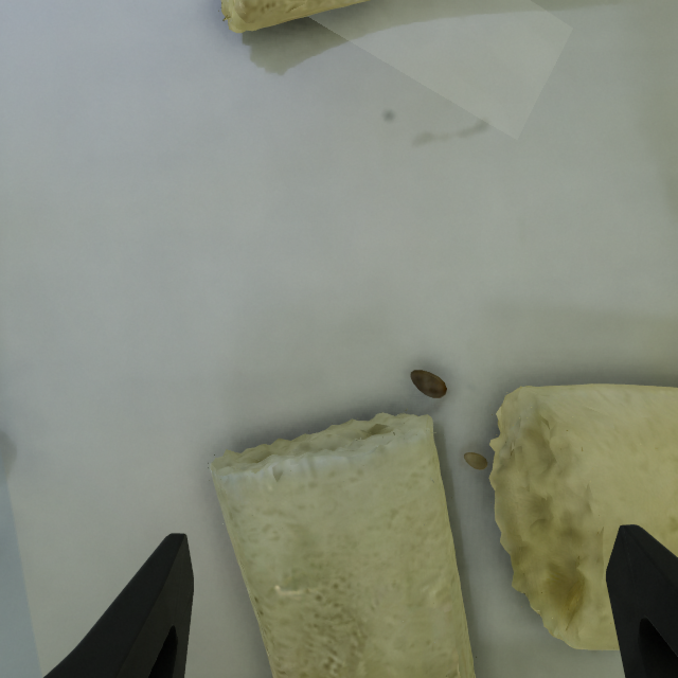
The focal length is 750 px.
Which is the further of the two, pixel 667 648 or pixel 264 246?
pixel 264 246

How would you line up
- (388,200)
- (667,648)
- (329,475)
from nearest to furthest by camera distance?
(667,648) → (329,475) → (388,200)

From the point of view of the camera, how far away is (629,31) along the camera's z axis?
227 millimetres

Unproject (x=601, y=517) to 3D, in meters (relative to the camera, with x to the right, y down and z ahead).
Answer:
(0.071, 0.048, 0.204)

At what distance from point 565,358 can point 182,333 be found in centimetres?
12.1

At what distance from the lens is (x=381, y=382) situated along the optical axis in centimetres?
23.8

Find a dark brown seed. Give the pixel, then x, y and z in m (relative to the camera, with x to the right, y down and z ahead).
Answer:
(432,387), at (0.029, 0.015, 0.233)

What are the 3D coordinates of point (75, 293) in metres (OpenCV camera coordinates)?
(-0.082, -0.014, 0.234)

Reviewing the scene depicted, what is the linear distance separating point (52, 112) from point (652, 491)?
20.6 centimetres

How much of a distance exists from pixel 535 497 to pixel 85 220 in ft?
0.522

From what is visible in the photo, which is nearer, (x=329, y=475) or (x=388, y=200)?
(x=329, y=475)

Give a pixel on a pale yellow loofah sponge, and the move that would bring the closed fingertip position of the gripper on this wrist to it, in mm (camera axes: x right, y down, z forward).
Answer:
[319,536], offset (-16, 14, 66)

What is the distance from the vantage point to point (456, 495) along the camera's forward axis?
0.795ft

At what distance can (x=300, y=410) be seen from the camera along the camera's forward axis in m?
0.239

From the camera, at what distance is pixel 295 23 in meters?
0.226

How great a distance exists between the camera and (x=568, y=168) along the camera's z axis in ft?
0.758

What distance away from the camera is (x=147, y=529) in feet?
0.797

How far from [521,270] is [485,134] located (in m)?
0.043

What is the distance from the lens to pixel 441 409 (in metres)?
0.239
